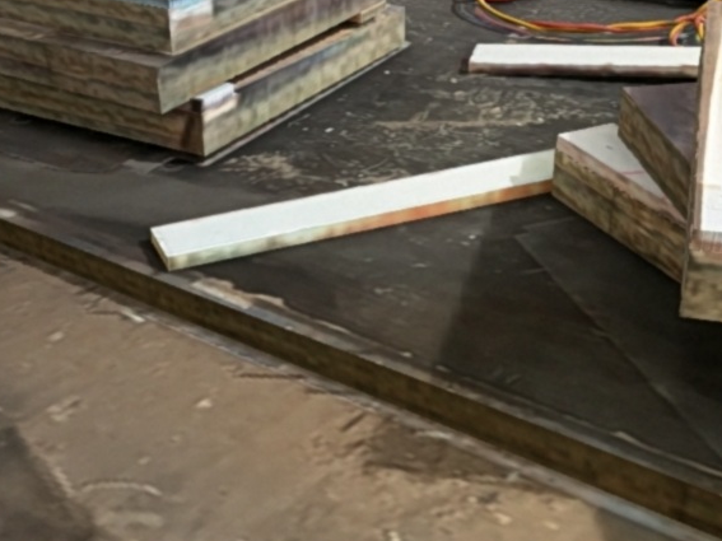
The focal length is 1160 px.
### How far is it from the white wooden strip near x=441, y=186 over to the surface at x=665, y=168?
About 0.099m

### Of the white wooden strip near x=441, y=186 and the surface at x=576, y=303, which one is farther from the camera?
The white wooden strip near x=441, y=186

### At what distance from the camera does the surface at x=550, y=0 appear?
About 0.746m

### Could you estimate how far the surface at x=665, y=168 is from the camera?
About 0.433m

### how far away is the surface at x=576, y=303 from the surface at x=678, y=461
About 0.093m

